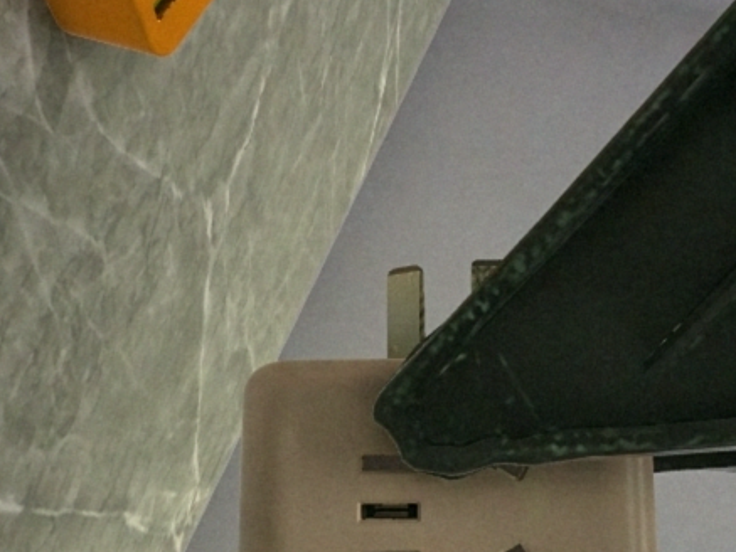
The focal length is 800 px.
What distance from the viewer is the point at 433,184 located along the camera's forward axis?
56.2 centimetres

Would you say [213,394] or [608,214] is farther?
[213,394]

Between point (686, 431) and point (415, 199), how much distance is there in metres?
0.470

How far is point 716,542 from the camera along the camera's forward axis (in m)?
0.425

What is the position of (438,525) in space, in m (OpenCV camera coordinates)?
(0.009, 0.032, 0.101)

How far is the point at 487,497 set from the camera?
0.331ft

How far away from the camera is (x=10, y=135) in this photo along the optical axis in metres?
0.235

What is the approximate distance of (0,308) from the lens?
0.818 ft

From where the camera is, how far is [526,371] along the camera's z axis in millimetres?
100

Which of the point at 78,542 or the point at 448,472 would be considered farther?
the point at 78,542

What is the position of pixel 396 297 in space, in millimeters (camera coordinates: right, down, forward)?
(5, 4, 131)

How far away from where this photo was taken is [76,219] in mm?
272

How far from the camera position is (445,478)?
100mm

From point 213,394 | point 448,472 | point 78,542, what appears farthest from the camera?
point 213,394

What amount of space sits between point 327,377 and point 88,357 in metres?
0.216

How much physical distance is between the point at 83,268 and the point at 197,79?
0.286 ft

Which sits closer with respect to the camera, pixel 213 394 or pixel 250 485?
pixel 250 485

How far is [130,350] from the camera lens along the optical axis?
0.326m

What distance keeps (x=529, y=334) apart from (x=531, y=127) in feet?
1.656

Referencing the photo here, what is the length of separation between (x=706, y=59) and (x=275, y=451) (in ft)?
0.236

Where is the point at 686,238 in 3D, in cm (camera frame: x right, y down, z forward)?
(4.2, -0.5, 10.2)

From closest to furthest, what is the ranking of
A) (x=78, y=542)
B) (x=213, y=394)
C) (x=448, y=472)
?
(x=448, y=472) < (x=78, y=542) < (x=213, y=394)
